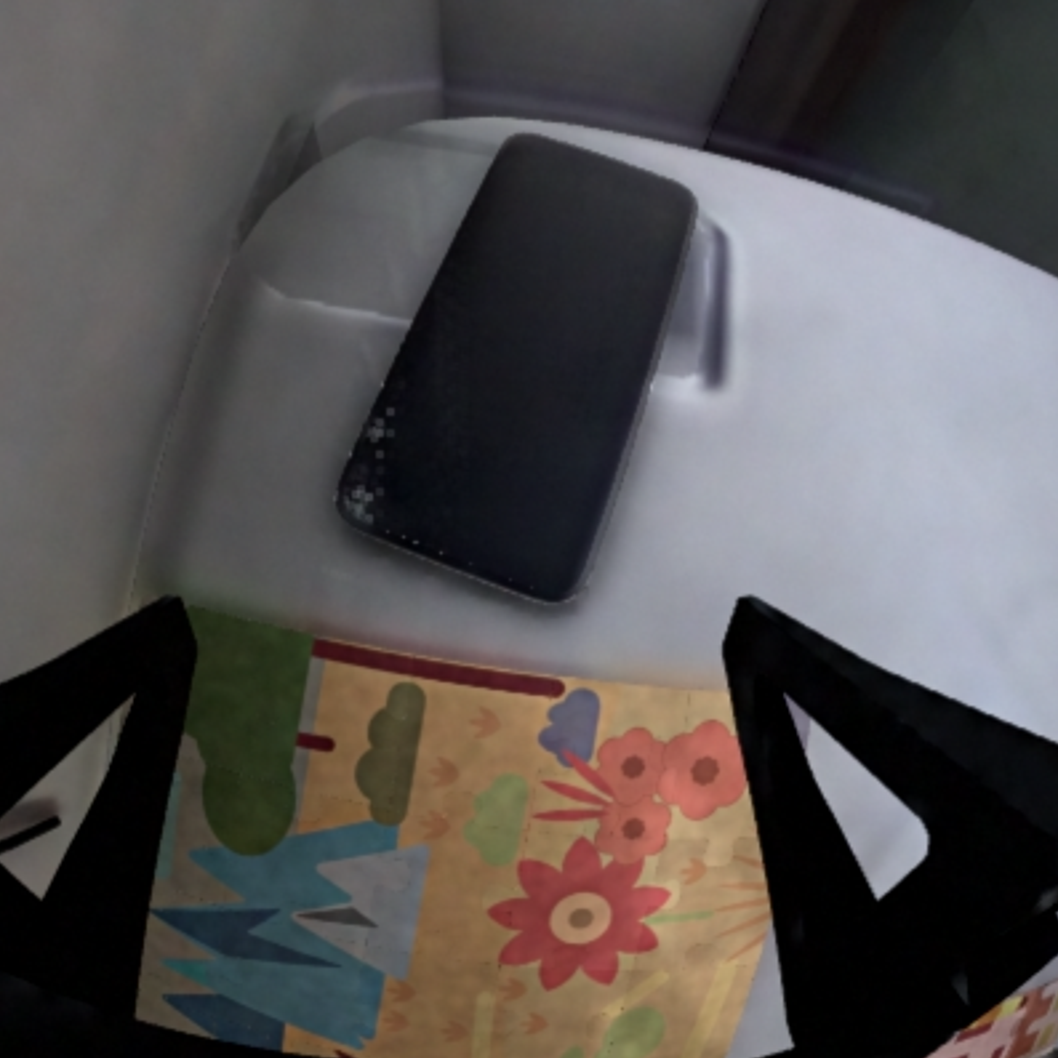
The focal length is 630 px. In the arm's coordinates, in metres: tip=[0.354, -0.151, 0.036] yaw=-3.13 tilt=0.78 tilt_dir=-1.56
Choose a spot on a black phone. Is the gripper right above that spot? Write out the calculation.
Black phone: at (475, 473)
Spot straight below the gripper: (460, 631)
Gap right in the picture ≈ 0.005 m
Gap up in the picture ≈ 0.049 m
Picture right, in the arm's axes = (cos(yaw), sin(yaw)) = (cos(-3.13), sin(-3.13)) = (-1.000, -0.012)
Picture up, in the arm's axes = (-sin(yaw), cos(yaw)) = (0.012, -1.000)
Move = gap right * picture right + gap up * picture up = 0.005 * (-1.000, -0.012) + 0.049 * (0.012, -1.000) = (-0.004, -0.049) m
New position = tip + move = (0.354, -0.151) + (-0.004, -0.049) = (0.350, -0.200) m
Length of the move = sqrt((-0.004)^2 + (-0.049)^2) = 0.049 m
Lined up (within 0.02 m)? 0.049 >= 0.02, so no
